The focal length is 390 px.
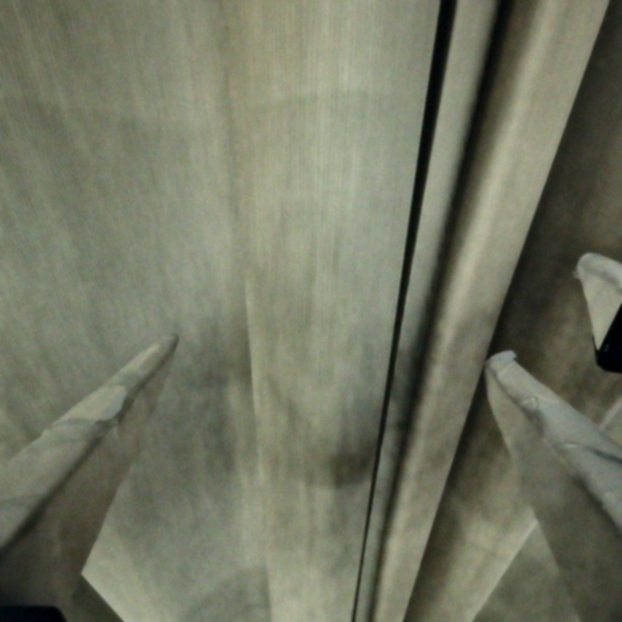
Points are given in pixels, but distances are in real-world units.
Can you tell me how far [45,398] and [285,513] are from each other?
0.156 meters

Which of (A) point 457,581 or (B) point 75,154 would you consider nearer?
(B) point 75,154

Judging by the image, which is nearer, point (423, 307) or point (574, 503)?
point (574, 503)

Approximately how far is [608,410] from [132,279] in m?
0.309

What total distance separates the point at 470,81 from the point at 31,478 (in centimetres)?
18.6

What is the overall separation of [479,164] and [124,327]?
21.4cm

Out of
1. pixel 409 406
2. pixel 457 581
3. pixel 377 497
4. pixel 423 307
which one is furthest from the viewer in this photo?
pixel 457 581

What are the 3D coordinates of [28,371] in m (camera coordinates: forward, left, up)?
(0.216, 0.157, -0.034)

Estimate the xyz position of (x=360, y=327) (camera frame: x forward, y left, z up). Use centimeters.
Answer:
(14.0, -1.8, -0.6)

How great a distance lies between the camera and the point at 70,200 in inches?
7.55

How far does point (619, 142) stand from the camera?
0.589ft

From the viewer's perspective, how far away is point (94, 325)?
0.226 meters

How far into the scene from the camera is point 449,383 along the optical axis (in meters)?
0.227

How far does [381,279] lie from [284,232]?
3.7 centimetres

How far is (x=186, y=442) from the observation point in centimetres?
32.6

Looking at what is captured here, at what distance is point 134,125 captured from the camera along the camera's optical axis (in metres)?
0.203

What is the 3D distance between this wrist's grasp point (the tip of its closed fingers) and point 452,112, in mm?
107

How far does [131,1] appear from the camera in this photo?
0.183 m

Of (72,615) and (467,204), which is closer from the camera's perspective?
(467,204)

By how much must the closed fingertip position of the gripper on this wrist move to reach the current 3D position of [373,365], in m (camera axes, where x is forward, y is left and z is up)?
(0.021, -0.022, -0.009)

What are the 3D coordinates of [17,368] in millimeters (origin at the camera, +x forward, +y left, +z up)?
(212, 161, -32)

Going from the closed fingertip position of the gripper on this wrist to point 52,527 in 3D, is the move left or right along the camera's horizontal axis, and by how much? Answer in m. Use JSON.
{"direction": "left", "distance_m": 0.051}

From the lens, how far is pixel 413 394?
9.58 inches

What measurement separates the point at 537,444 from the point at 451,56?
134mm

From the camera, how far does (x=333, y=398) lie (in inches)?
6.25

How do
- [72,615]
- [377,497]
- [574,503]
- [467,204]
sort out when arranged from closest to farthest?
1. [574,503]
2. [467,204]
3. [377,497]
4. [72,615]

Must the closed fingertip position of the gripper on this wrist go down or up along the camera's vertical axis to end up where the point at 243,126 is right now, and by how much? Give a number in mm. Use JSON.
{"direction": "up", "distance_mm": 72}
